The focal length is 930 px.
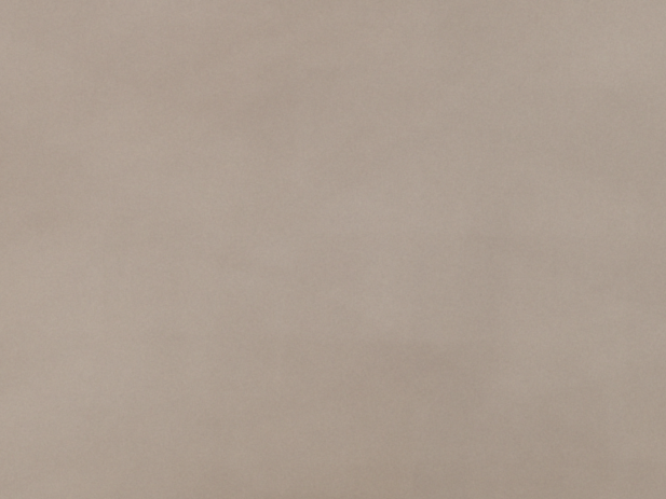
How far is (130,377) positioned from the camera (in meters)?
0.069

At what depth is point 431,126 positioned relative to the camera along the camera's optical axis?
7.2 cm

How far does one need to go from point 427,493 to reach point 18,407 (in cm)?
3.1

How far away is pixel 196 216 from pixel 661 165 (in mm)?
36

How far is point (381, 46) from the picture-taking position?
0.239 ft

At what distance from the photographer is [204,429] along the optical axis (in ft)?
0.226

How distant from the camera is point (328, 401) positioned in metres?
0.069

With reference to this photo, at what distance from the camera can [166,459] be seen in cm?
6.9

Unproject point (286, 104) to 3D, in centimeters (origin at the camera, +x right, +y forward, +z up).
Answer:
(-0.4, 7.2, 1.1)

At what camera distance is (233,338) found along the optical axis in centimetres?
7.0

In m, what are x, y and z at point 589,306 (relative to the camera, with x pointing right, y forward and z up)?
(0.020, 0.071, -0.004)

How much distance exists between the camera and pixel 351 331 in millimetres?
70

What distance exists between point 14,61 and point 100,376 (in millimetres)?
25

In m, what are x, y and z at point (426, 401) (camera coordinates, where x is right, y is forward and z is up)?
(0.007, 0.069, -0.011)

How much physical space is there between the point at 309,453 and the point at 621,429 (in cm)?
2.3

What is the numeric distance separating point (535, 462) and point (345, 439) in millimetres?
14

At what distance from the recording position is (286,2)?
7.3 cm
